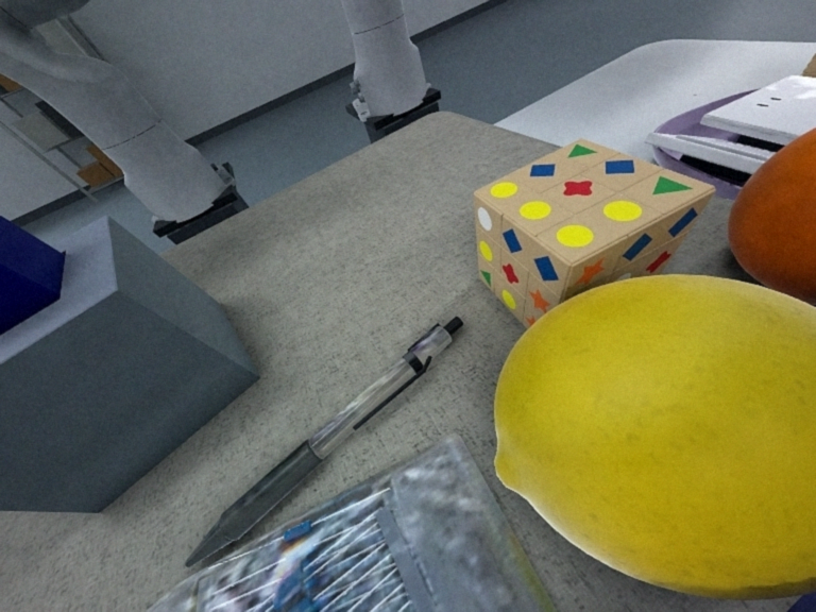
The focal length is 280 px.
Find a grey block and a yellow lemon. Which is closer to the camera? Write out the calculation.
Grey block: at (72, 402), depth ~ 10.4 cm
Yellow lemon: at (694, 474), depth ~ 4.4 cm
Compare the depths: 4.4 < 10.4
Answer: yellow lemon
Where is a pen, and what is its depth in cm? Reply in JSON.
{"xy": [413, 361], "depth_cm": 12.8}
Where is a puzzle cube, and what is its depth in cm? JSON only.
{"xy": [590, 201], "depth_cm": 9.7}
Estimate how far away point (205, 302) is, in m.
0.178
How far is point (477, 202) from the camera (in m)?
0.118
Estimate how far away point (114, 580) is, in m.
0.113
